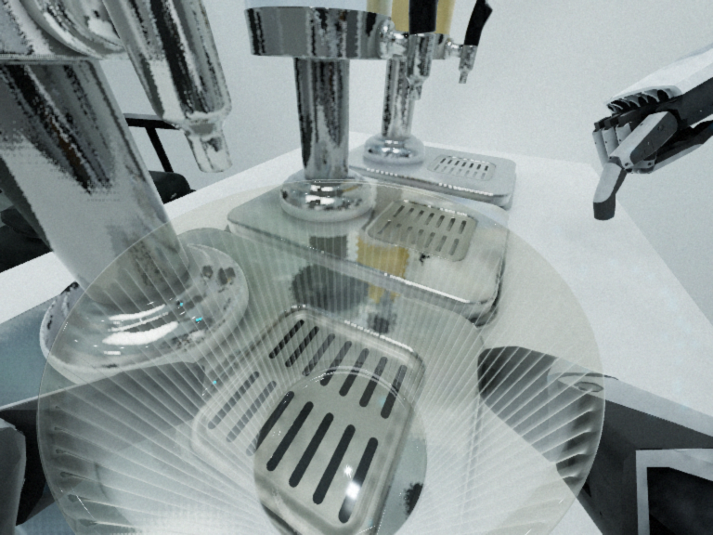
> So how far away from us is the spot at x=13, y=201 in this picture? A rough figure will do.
11cm
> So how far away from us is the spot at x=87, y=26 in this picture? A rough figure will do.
7cm
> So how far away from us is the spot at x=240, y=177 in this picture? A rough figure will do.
46cm
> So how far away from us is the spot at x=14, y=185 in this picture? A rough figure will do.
11cm
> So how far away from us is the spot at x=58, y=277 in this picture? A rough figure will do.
25cm
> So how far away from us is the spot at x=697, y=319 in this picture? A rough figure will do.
23cm
